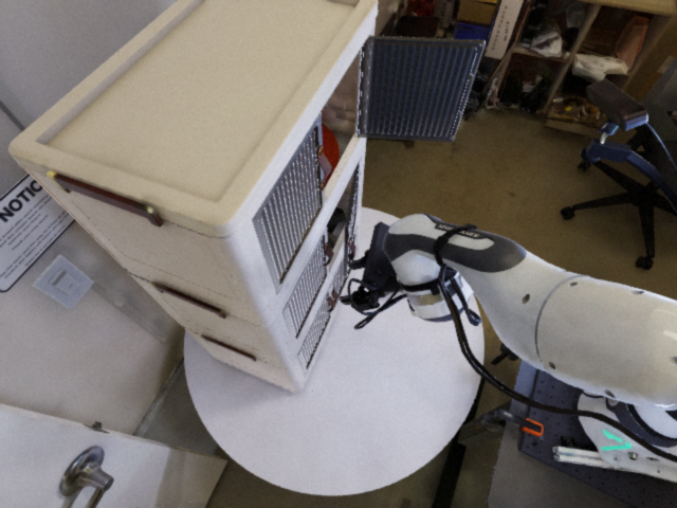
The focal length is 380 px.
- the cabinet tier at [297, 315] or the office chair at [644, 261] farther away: the office chair
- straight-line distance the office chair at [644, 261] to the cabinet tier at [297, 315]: 2120 millimetres
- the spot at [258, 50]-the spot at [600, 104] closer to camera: the spot at [258, 50]
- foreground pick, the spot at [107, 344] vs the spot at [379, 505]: the spot at [107, 344]
